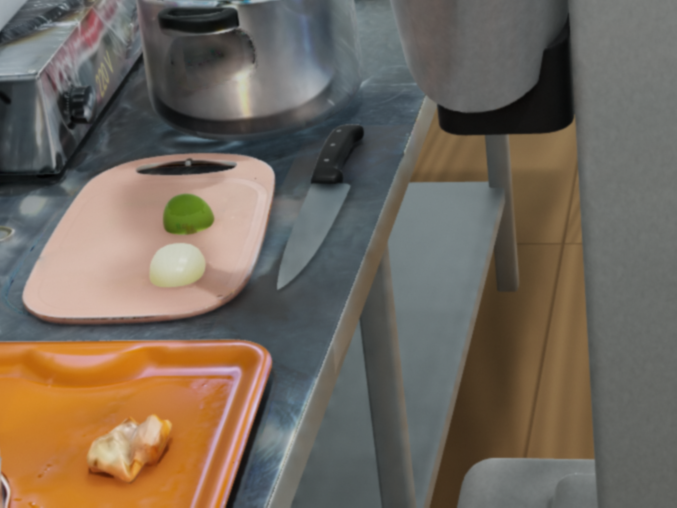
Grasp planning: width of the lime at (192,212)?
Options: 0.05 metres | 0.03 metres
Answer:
0.05 metres
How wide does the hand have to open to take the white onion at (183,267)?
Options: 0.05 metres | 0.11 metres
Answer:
0.05 metres
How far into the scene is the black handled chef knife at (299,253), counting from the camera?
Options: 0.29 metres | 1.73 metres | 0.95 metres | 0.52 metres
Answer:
1.73 metres
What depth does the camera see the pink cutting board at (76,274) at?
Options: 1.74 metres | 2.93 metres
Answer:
1.74 metres
